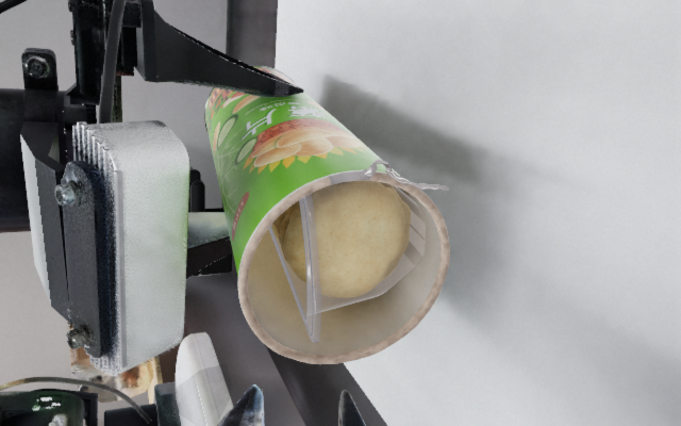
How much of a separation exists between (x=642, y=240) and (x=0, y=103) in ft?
0.706

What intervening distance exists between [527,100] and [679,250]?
68mm

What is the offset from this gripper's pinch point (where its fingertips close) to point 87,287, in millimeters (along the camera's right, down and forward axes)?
(-63, -22, 34)

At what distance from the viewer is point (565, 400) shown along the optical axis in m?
0.161

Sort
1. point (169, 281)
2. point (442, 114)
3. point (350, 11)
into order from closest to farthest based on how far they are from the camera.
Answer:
point (169, 281), point (442, 114), point (350, 11)

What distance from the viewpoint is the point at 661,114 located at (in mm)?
129

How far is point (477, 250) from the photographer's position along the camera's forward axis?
197 mm

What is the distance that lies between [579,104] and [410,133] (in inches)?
3.73

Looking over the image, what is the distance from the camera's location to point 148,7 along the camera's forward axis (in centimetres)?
17.3

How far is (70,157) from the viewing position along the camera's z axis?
18.2 cm

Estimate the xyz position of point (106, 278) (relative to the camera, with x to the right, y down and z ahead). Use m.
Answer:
(-0.064, 0.018, 0.137)

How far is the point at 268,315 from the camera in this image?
174 mm

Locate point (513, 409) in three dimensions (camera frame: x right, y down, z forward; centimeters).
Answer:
(6.3, 7.2, 18.3)

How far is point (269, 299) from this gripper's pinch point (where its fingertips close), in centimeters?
8.3

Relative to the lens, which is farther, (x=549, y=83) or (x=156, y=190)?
(x=549, y=83)

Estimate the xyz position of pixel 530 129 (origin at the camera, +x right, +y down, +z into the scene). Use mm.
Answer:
(64, -28, 169)

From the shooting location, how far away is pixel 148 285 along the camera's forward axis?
14.5cm

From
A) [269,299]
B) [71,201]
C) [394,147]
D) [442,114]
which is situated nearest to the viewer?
[71,201]

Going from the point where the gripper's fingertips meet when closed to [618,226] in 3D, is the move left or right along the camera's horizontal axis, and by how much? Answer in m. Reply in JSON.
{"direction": "right", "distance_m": 0.086}

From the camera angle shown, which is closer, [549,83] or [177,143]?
[177,143]

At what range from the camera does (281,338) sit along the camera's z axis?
167 mm

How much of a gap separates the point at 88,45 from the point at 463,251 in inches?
6.68

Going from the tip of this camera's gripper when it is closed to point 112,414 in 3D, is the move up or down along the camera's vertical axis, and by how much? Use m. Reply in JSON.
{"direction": "down", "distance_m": 0.123}

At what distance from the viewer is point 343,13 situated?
0.977ft

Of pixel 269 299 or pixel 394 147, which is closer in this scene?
pixel 269 299

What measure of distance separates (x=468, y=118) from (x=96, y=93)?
5.93 inches

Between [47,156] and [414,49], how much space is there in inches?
6.23
